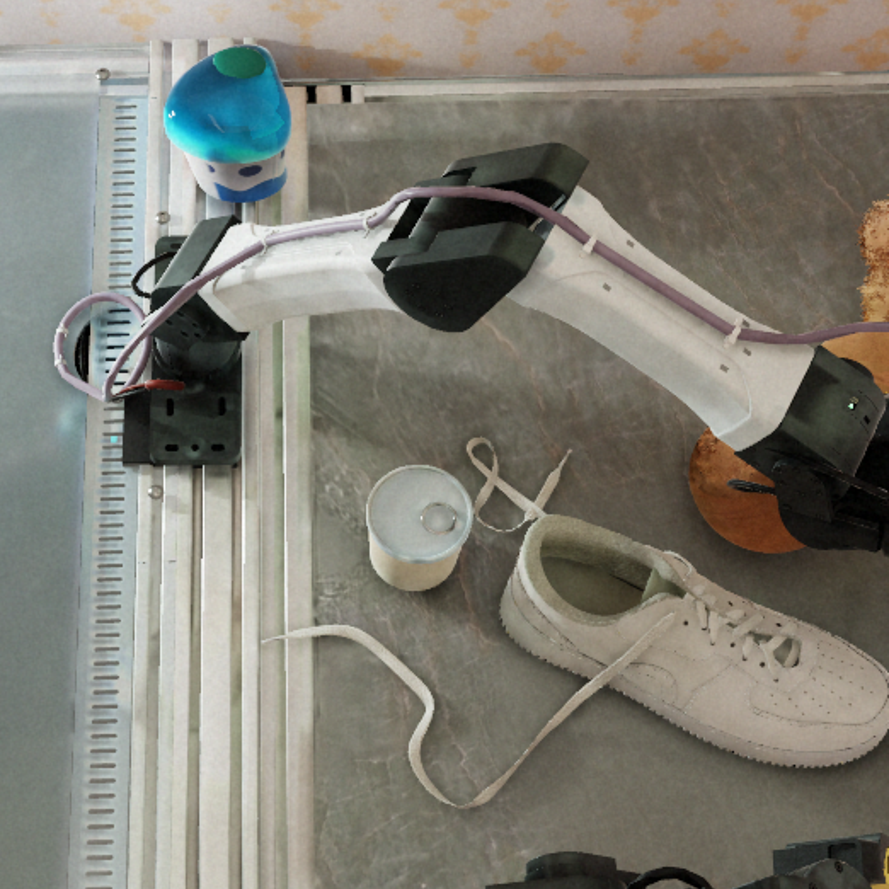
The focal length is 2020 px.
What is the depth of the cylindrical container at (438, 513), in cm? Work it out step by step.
Actual span ≈ 9.4 cm
Edge pixels: (419, 465), (419, 590)
Span in pixels = 590 - 465 = 125 px
Depth = focal length × actual span / span in pixels = 2020 × 9.4 / 125 = 151.9 cm
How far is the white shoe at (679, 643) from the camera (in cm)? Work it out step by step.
Actual span ≈ 27.8 cm
Edge pixels: (516, 565), (879, 740)
Span in pixels = √((879 - 516)² + (740 - 565)²) = 403 px
Depth = focal length × actual span / span in pixels = 2020 × 27.8 / 403 = 139.3 cm
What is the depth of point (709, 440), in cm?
145.9
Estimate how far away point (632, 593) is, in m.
1.443
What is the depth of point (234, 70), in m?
1.551
